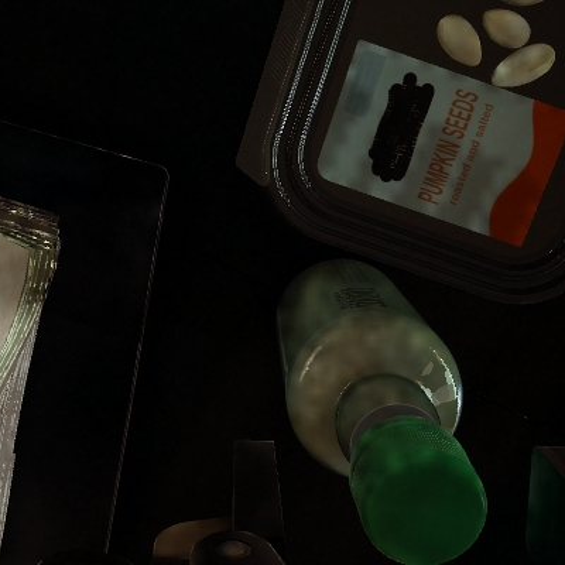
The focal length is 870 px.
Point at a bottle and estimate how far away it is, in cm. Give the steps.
Pixel: (345, 307)
Opposite edges: (284, 390), (433, 329)
Size in pixels = √((433 − 284)² + (390 − 329)²) = 161 px
Real size ≈ 4.3 cm
Depth = focal length × real size ÷ size in pixels = 870 × 4.3 ÷ 161 = 23.2 cm
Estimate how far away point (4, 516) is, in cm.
31.5
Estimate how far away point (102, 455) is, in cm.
30.9
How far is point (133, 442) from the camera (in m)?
0.349
